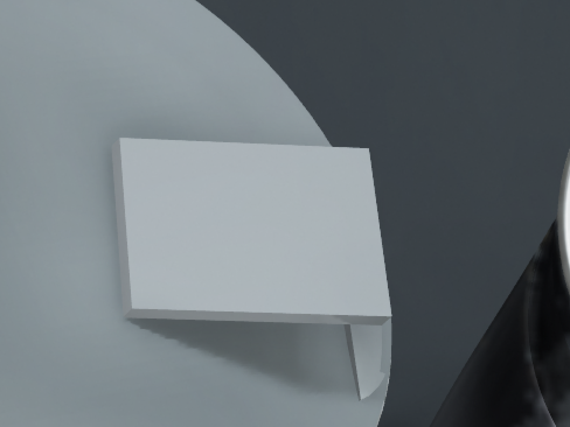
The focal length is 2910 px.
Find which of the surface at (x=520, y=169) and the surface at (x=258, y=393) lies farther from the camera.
surface at (x=520, y=169)
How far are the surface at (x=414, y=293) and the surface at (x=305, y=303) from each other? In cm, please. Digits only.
35
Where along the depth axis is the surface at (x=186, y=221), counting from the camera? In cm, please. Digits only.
36
